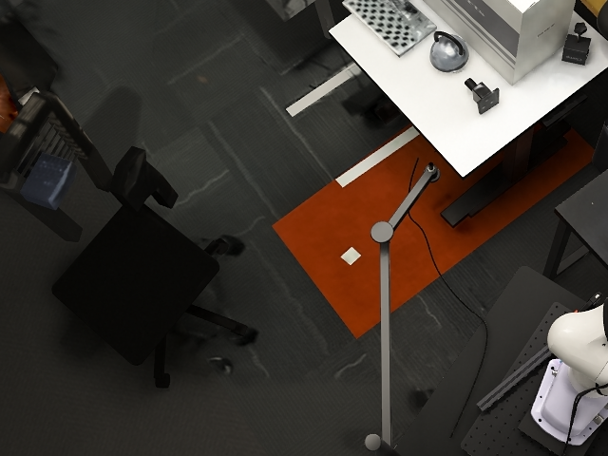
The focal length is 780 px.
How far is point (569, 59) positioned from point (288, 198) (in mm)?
1285

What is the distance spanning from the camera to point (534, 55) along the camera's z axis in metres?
2.501

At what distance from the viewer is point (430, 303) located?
3.047 metres

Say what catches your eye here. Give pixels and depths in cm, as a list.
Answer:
- perforated grey panel (386, 22): 273.4 cm
- grey kettle (443, 50): 258.5 cm
- black bracket (491, 99): 252.0 cm

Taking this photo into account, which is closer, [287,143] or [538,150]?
[538,150]

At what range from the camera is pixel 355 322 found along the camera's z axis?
10.102 feet

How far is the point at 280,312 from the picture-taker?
3155 mm

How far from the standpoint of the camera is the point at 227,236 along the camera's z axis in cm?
331.6

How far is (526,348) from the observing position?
6.606 feet

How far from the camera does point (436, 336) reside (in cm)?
299.9

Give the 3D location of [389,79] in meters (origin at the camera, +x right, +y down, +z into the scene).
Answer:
(0.291, -0.510, 2.677)

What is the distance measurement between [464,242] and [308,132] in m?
0.837

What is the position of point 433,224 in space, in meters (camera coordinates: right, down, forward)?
(0.524, -0.013, 3.153)

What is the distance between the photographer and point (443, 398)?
2.023 metres

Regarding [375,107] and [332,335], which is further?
[375,107]

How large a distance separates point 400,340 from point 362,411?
1.010 feet

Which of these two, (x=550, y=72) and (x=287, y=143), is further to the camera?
(x=287, y=143)

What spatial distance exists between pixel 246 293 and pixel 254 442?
1.950 feet
